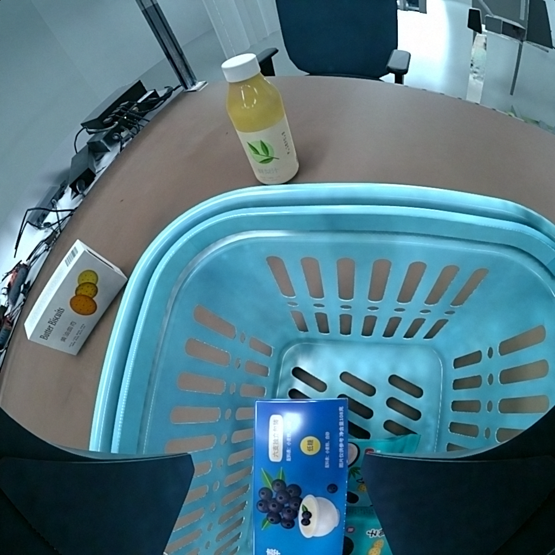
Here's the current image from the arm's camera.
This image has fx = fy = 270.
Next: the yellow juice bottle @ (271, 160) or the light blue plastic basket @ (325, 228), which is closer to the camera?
The light blue plastic basket.
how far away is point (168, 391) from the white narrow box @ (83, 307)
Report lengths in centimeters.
Best guess: 29.8 centimeters.
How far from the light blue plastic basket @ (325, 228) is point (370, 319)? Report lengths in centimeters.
Close to 16.9 centimeters.
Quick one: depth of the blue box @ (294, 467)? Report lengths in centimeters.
I'd estimate 14.1 centimeters.
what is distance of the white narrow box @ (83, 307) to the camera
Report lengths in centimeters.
About 31.5 centimeters from the camera.
